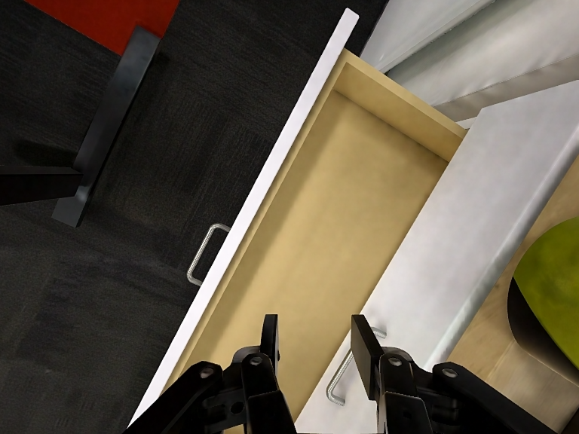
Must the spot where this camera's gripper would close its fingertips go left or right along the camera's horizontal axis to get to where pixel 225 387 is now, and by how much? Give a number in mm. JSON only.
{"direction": "left", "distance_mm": 39}

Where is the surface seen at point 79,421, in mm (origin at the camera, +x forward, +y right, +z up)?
(1105, -874, -852)

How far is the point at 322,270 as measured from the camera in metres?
0.495

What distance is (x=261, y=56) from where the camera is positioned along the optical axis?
0.954m

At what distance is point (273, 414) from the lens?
78 millimetres

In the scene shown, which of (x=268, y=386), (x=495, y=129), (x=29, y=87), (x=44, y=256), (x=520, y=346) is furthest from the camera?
(x=44, y=256)

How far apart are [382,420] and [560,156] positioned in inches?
11.03

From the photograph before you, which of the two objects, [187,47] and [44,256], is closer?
[187,47]

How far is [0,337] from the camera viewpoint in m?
1.015

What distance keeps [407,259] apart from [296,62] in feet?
2.902

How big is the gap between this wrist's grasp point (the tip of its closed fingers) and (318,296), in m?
0.362

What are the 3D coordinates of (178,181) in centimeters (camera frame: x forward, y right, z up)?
(99.2, -41.5, 13.4)

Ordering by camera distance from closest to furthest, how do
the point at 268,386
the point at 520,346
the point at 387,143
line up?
the point at 268,386, the point at 520,346, the point at 387,143

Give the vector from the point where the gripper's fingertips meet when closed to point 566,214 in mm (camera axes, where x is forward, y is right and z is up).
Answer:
(51, 199, 67)

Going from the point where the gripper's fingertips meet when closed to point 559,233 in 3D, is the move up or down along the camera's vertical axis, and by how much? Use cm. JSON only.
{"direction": "up", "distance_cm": 5.3}

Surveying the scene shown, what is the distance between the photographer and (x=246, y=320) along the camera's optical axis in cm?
49.5

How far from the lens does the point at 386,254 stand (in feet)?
1.651

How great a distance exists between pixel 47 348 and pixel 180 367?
41.81 inches

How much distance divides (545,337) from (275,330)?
6.75 inches

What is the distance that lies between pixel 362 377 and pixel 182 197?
992mm

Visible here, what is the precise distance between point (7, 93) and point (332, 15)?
3.748 ft

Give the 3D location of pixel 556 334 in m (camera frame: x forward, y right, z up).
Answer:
(0.158, 0.159, -0.070)

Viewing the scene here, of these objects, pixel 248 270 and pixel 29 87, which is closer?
pixel 248 270

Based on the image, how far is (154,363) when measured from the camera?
1099 mm

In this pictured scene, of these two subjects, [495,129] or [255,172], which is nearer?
[495,129]

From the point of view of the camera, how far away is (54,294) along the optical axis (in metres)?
1.010

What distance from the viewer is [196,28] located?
917 mm
